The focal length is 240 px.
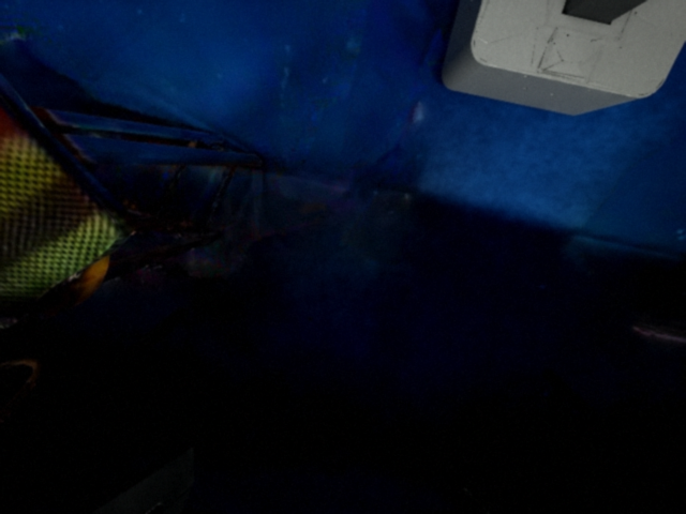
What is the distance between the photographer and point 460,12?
2.221 ft

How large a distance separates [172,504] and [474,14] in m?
0.911

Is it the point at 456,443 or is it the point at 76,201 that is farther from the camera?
the point at 76,201

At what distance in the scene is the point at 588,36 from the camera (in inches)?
22.53

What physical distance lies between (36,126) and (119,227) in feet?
0.436

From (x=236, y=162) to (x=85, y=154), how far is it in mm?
410

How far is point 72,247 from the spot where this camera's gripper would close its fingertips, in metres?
0.388

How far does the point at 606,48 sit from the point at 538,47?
163 millimetres

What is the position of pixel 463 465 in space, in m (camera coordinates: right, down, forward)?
(0.036, 0.062, 0.072)

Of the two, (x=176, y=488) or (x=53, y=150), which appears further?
(x=53, y=150)

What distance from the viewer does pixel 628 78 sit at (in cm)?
59.9

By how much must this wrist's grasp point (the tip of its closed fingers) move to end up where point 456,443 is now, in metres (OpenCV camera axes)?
(0.045, -0.012, -0.008)

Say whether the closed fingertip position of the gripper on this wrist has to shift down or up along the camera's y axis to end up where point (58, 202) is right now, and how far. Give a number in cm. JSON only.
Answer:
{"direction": "up", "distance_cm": 13.4}

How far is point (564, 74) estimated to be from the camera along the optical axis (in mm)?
597

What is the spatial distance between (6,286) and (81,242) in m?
0.134

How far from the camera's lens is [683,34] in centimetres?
57.1

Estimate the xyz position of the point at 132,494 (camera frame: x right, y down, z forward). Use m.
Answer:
(-0.054, 0.060, 0.062)

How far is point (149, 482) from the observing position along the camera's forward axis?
6.7cm

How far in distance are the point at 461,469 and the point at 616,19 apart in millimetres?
991

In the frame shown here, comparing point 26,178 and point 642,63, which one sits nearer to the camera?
point 26,178

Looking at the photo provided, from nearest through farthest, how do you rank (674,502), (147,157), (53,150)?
(53,150), (147,157), (674,502)

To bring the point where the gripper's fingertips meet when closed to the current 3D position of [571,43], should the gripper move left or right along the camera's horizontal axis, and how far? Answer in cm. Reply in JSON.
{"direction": "right", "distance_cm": 55.2}

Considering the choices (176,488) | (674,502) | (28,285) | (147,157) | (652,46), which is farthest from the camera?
(674,502)

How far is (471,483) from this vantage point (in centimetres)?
6.8

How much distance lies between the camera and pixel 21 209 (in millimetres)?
278

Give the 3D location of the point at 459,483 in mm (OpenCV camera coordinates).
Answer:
(36, 70, 75)

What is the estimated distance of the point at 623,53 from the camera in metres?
0.582
